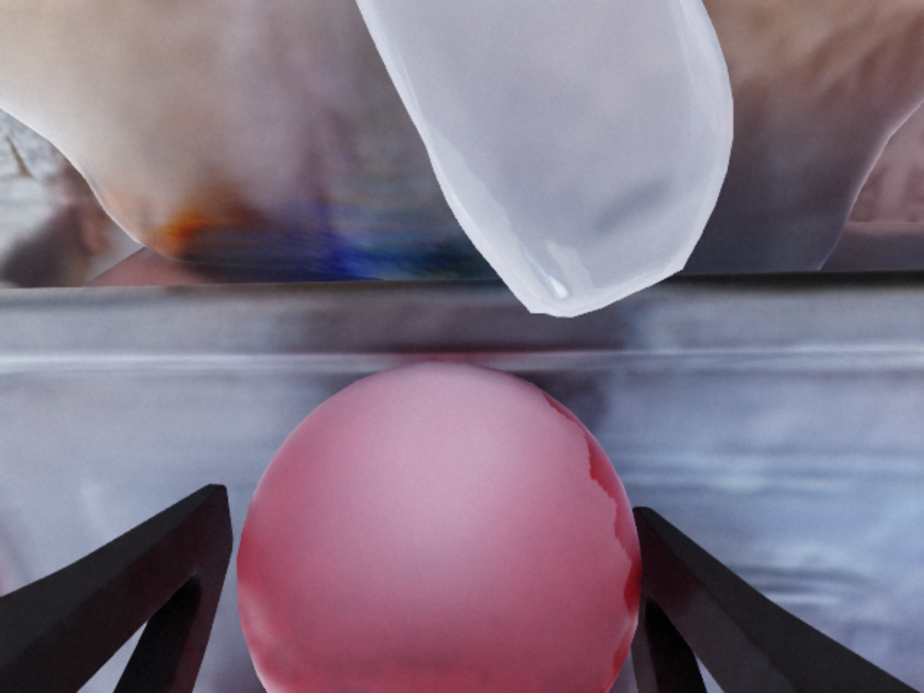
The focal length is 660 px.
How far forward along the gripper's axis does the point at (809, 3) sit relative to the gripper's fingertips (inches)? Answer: 1.8 inches
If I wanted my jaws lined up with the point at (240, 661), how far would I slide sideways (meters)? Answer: 0.048 meters left
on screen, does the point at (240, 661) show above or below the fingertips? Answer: below
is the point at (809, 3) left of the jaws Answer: no
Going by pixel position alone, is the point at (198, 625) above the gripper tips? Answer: no
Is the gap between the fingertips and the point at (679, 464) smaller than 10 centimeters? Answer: yes
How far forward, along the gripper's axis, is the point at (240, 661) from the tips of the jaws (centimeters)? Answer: 1.9 centimeters
